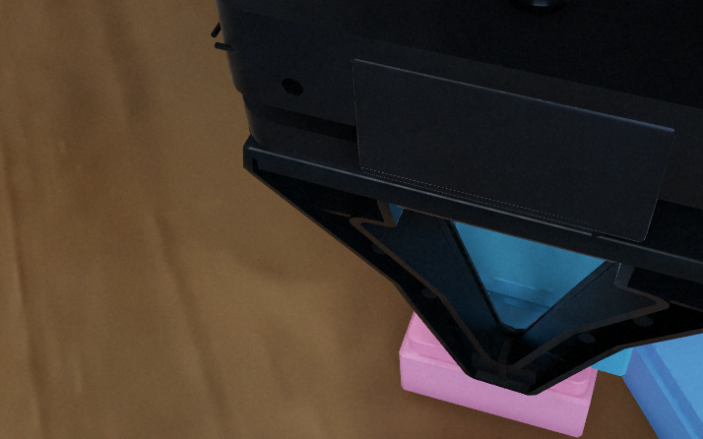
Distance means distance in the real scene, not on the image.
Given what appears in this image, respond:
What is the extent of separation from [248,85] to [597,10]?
3.6cm

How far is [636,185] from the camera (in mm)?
96

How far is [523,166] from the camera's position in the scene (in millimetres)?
100

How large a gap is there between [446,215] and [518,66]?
3.1 centimetres

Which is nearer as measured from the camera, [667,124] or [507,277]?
[667,124]

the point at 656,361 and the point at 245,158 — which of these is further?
the point at 656,361

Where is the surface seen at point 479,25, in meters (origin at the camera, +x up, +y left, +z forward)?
(0.018, -0.012, 0.094)

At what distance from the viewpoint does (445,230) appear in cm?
15.6

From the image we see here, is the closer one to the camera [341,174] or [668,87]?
[668,87]

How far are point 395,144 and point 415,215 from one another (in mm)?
44

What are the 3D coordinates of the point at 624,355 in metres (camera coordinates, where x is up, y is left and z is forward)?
(-0.026, -0.052, 0.192)

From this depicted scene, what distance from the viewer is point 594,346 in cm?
16.0

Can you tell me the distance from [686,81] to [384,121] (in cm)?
2.9

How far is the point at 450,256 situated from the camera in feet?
0.520

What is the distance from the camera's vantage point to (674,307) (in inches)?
5.41

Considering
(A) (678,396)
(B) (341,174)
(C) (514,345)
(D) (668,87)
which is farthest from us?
(A) (678,396)

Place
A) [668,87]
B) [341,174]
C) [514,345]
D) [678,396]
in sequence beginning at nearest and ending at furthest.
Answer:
[668,87] → [341,174] → [514,345] → [678,396]

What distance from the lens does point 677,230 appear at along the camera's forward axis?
0.111m

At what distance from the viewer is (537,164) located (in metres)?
0.099

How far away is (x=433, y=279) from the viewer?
15.4 cm

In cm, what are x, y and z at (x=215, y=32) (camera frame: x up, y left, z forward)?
(2.0, 1.4, 10.5)
